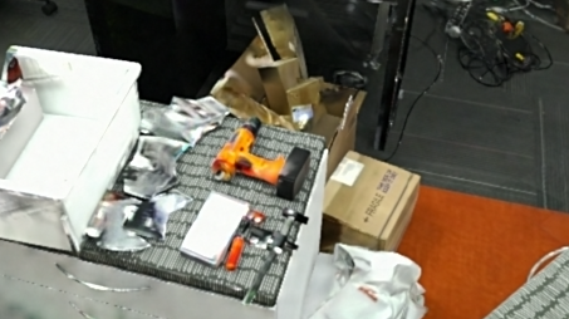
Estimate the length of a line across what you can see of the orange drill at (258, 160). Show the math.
Actual size ≈ 19.8 cm
Edge pixels: (228, 142), (301, 188)
Size in pixels = √((301 − 228)² + (188 − 142)²) = 86 px
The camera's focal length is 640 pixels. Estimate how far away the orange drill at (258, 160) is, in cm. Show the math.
Distance from the camera = focal length × actual size / size in pixels = 640 × 19.8 / 86 = 147.3 cm
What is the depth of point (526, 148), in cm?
236.7
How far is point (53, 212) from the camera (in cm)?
121.2
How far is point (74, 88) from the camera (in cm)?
151.4
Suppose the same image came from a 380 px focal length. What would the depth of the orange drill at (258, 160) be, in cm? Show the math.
Distance from the camera = focal length × actual size / size in pixels = 380 × 19.8 / 86 = 87.5 cm
